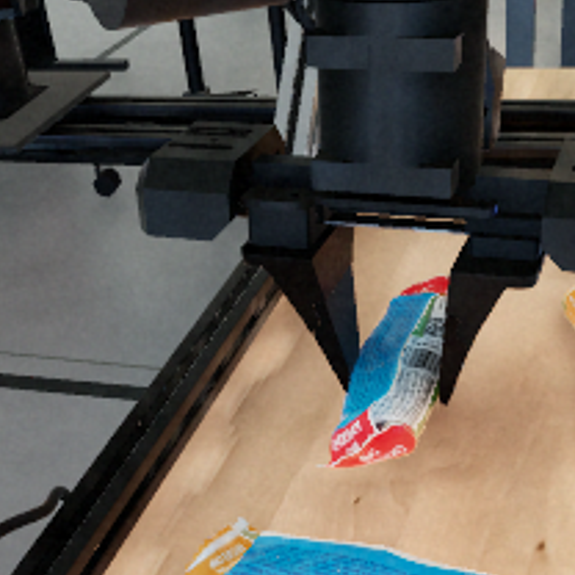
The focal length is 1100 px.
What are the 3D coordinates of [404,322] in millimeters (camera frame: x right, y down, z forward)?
(48, 15, 451)

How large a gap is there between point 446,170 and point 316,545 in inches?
5.12

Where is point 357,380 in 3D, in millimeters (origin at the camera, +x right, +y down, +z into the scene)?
(27, 36, 424)

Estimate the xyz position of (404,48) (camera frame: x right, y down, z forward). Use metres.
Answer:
(0.037, -0.073, 0.356)

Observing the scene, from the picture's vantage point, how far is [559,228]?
0.360 meters

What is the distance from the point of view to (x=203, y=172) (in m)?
0.401

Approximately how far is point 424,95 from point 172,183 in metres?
0.096

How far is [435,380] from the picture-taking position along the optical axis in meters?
0.429

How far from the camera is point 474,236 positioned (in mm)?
389

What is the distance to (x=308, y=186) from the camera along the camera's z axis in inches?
16.23

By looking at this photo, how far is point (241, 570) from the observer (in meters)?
0.349

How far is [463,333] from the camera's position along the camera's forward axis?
39.8 cm

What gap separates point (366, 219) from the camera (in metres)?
0.415

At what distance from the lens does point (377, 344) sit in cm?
44.4

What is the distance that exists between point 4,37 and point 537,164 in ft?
1.175
